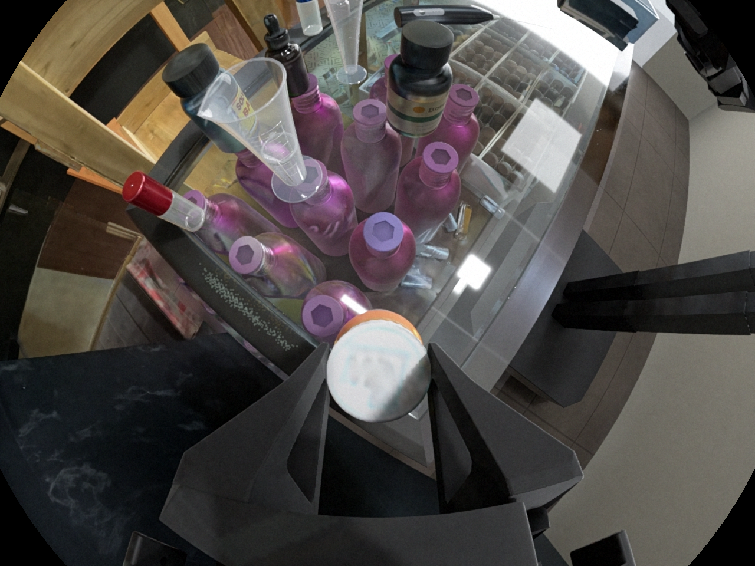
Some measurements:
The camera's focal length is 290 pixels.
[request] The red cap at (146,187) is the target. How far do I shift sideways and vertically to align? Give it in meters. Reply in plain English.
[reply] Move the gripper 0.164 metres left and 0.065 metres up.
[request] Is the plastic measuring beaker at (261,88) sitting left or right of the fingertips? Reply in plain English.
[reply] Left, that's it.
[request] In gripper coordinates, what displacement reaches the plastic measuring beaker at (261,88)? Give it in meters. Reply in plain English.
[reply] Using the gripper's own axes, the move from the fingertips to the plastic measuring beaker at (261,88) is 0.073 metres left, 0.116 metres up and 0.100 metres forward.
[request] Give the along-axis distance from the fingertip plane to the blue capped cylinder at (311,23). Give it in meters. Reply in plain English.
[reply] Still 0.280 metres.
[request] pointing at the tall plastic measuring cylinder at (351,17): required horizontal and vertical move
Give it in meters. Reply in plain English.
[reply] Just 0.022 metres left and 0.185 metres up.
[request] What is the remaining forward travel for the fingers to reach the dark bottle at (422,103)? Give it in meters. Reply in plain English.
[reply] 0.150 metres more.
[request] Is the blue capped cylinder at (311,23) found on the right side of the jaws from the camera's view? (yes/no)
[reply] no
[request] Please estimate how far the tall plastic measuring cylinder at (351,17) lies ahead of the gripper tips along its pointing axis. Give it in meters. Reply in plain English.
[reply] 0.169 metres along the approach axis.
